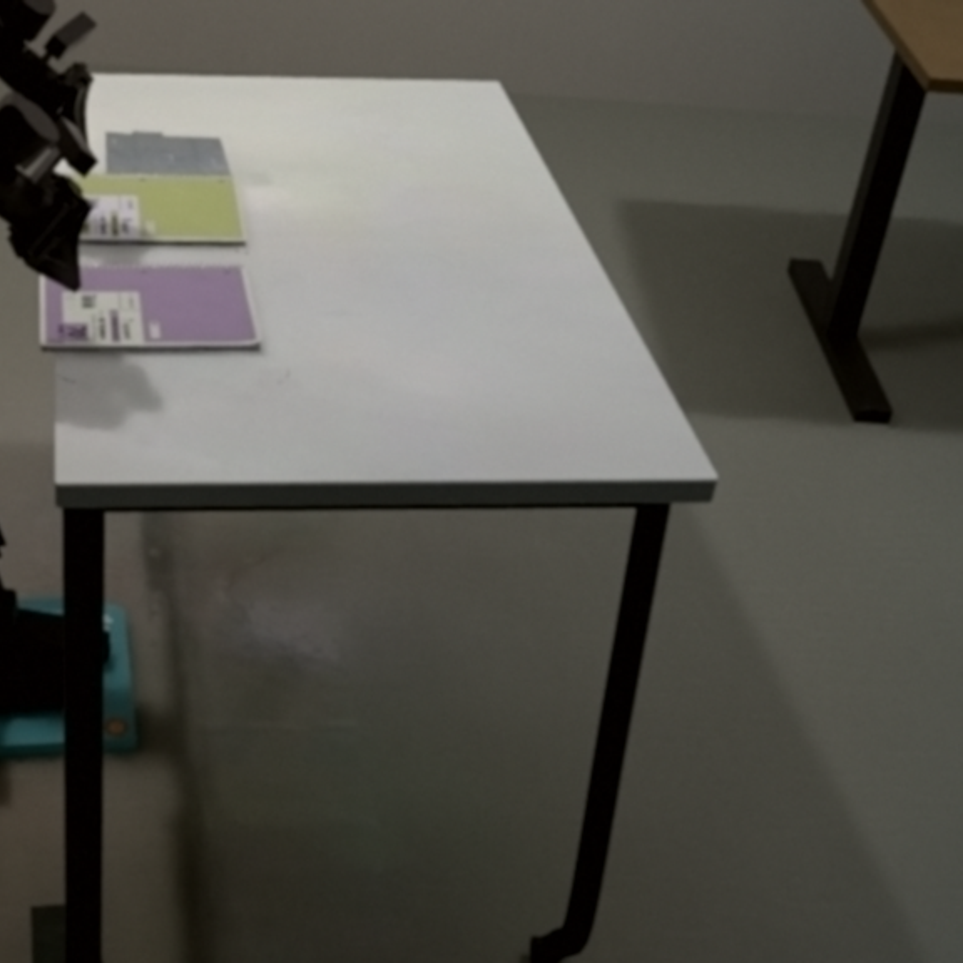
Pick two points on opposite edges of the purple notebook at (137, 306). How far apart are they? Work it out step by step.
Physical size ≈ 26.1 cm
Endpoints: (40, 307), (253, 306)
Size in pixels = sqrt((253 - 40)^2 + (307 - 306)^2) = 213 px
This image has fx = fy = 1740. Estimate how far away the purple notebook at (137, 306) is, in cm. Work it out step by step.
Depth = focal length * physical size / size in pixels = 1740 * 26.1 / 213 = 213.2 cm
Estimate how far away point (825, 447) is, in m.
3.353
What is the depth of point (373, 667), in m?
2.740
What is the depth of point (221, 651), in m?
2.753
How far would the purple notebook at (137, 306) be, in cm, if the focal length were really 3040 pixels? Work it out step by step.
Depth = focal length * physical size / size in pixels = 3040 * 26.1 / 213 = 372.5 cm
